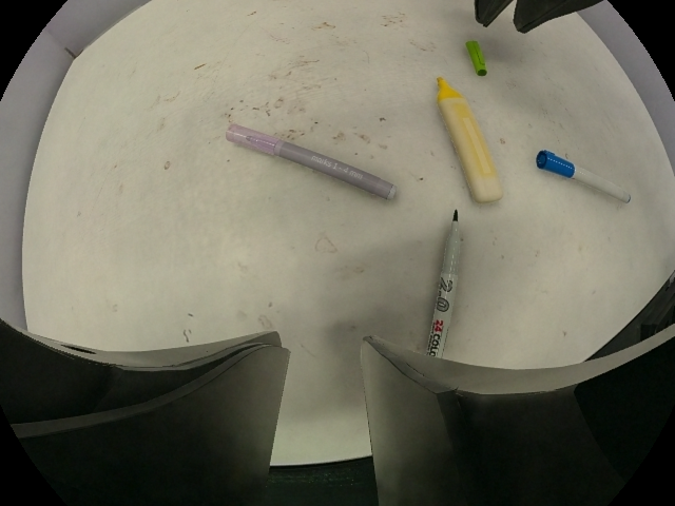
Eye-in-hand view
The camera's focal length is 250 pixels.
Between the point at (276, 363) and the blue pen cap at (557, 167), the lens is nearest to the point at (276, 363).
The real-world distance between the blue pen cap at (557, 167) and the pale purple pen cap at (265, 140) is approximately 0.22 m.
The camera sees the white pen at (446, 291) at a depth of 0.14 m.
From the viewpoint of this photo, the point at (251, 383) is 0.05 m away.
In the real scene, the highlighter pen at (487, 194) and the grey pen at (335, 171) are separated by 0.09 m, point to point.
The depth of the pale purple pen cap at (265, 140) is 0.15 m.
